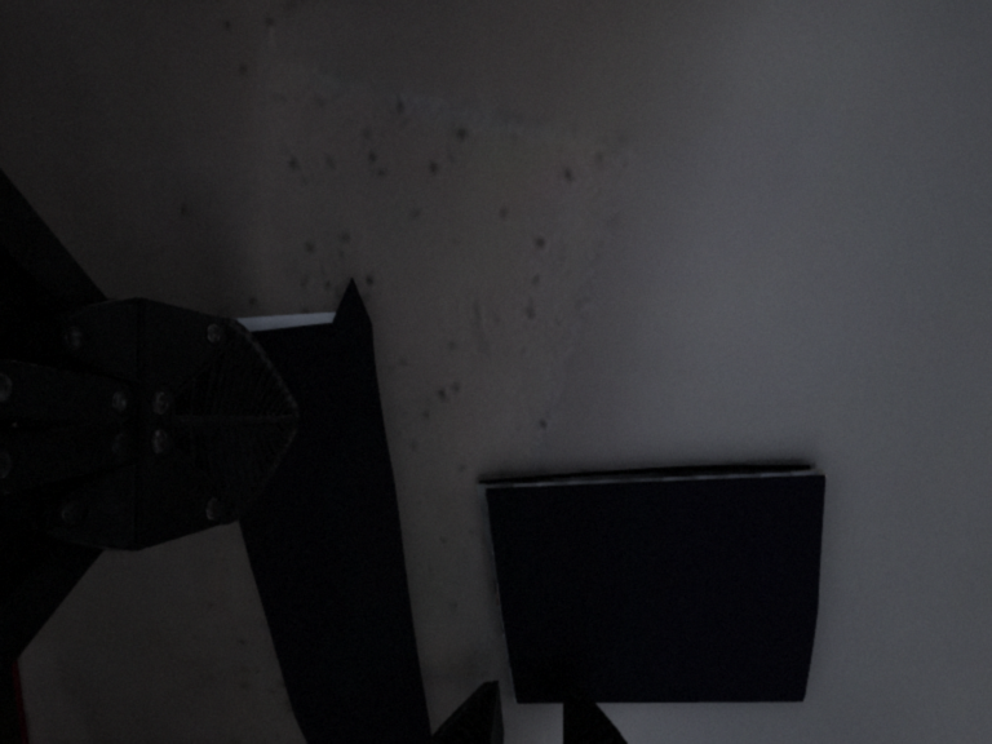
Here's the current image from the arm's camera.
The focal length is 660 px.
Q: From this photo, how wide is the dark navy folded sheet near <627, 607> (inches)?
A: 4.1 inches
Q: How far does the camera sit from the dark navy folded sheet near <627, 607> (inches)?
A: 8.8 inches
